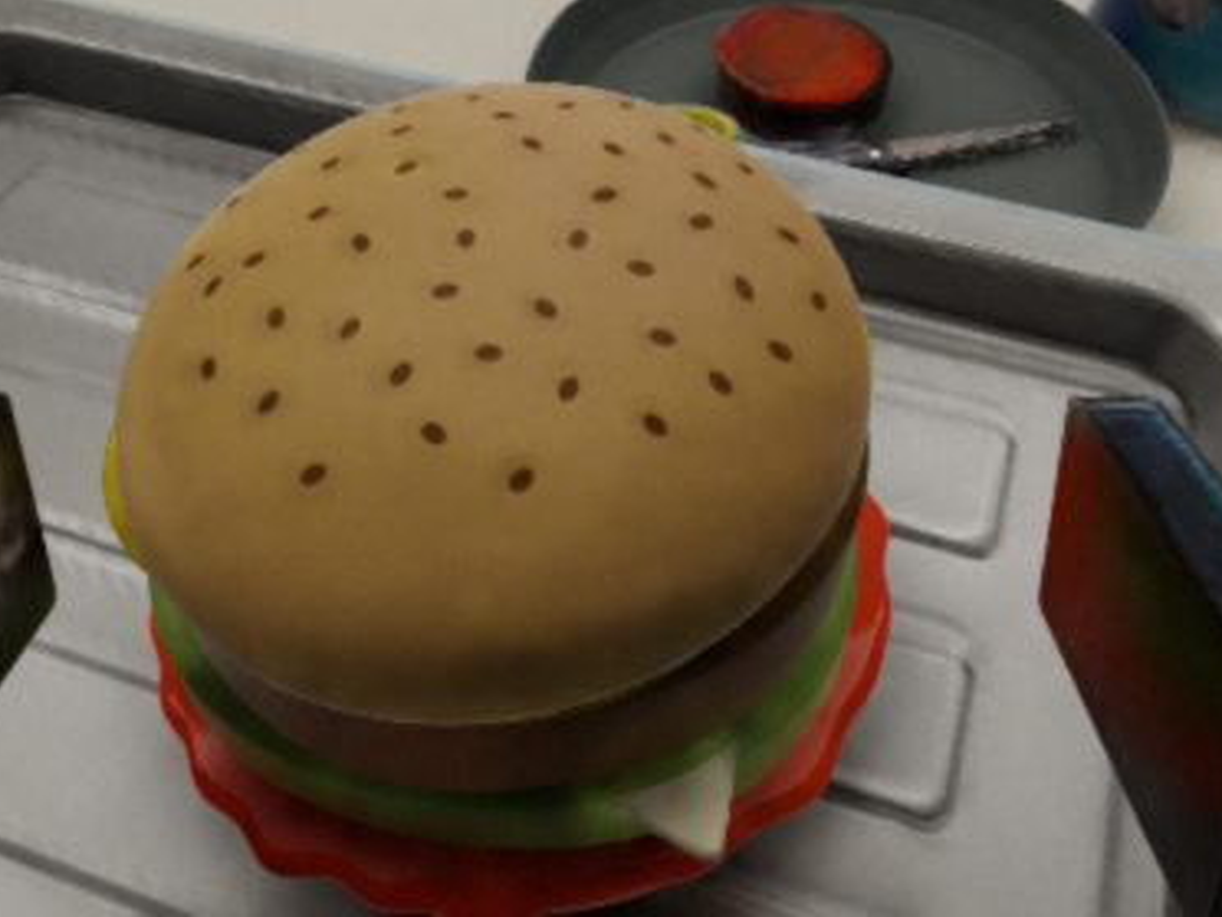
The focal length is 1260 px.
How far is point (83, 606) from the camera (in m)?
0.147
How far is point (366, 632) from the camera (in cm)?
8.8
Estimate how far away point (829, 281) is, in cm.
10.9
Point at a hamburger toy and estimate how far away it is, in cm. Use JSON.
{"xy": [629, 366], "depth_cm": 9.4}
